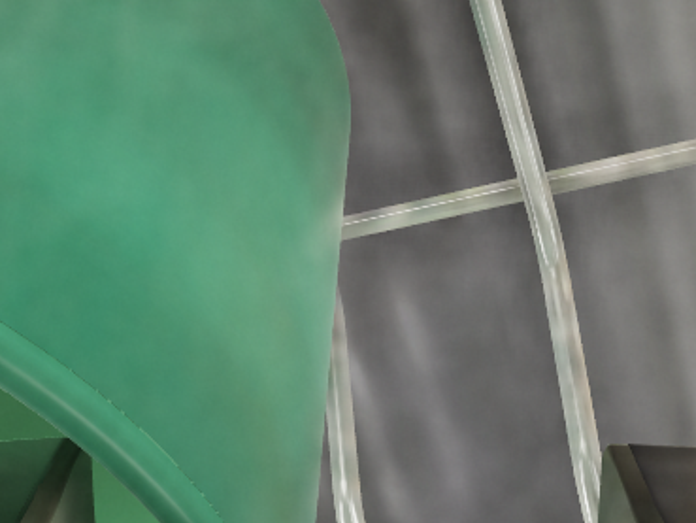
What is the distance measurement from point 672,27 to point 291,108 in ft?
0.239

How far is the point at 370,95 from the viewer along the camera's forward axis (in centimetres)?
17.3

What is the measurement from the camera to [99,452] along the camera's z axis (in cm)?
6.5

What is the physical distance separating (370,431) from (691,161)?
76 mm

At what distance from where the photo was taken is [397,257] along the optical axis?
0.612 ft

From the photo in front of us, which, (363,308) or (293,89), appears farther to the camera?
(363,308)

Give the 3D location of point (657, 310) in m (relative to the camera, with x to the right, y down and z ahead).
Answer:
(0.047, 0.007, 0.186)

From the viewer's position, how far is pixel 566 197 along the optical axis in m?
0.178

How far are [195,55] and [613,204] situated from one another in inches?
3.68

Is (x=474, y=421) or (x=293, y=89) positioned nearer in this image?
(x=293, y=89)

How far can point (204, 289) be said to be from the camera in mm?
81

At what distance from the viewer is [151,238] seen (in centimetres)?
7.9

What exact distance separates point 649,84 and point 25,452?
0.373 feet

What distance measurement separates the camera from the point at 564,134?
0.173 m

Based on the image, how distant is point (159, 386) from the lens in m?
0.071

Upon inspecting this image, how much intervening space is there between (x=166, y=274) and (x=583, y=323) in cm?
12.2

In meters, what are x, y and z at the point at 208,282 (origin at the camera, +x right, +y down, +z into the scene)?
(-0.009, 0.001, 0.082)

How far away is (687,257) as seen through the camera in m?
0.181

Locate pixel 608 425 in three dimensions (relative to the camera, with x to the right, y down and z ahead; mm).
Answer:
(42, 27, 199)

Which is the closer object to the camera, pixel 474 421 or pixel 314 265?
pixel 314 265

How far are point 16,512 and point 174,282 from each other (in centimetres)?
1.7
